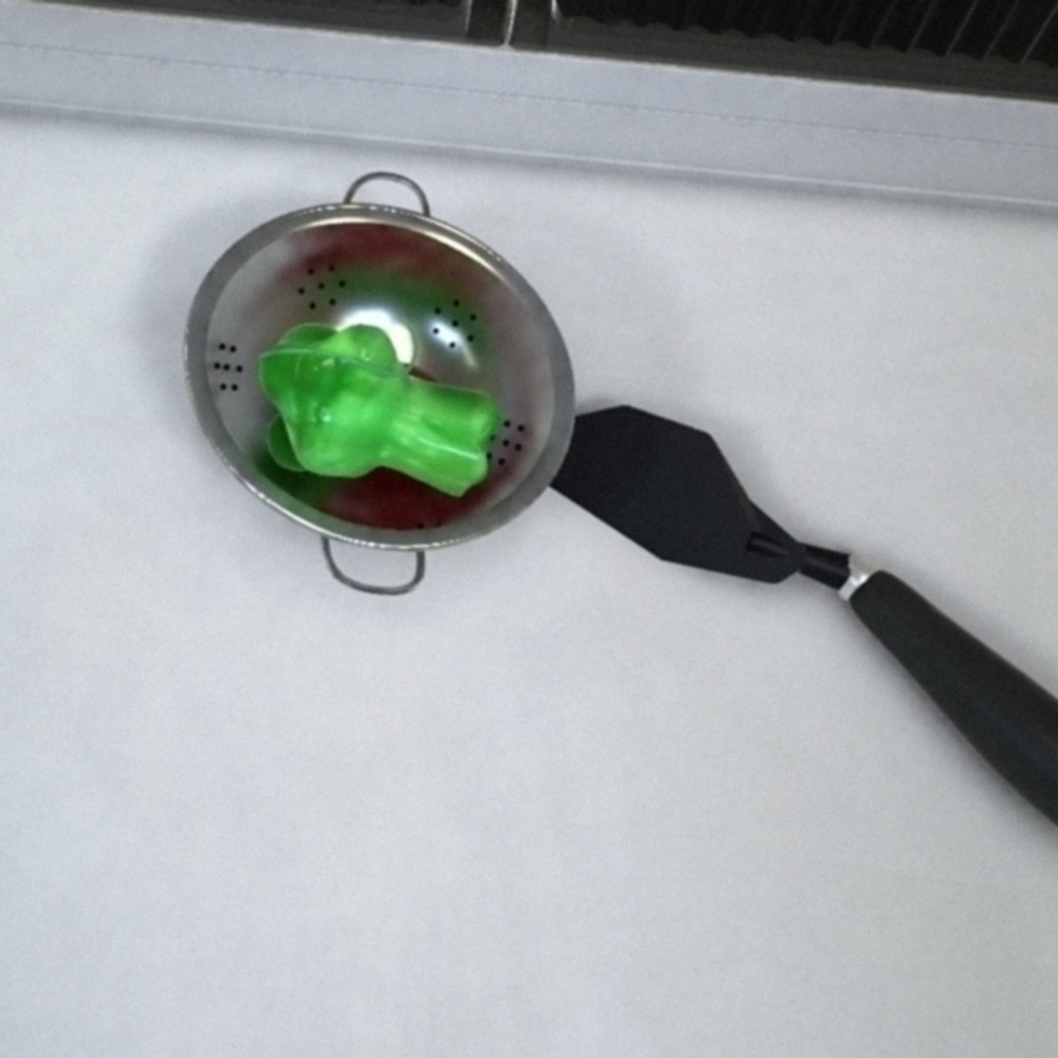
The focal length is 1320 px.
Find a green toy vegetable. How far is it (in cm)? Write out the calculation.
Pixel: (335, 431)
Opposite edges: (260, 379), (500, 417)
Apparent size = sqrt((500 - 260)^2 + (417 - 379)^2) = 243 px
True size: about 6.0 cm
Distance from the camera = focal length * true size / apparent size = 1320 * 6.0 / 243 = 32.6 cm
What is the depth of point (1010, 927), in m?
0.337
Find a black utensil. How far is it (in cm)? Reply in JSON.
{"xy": [623, 466], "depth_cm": 38.5}
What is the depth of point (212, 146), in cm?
44.7
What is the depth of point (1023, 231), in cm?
44.7
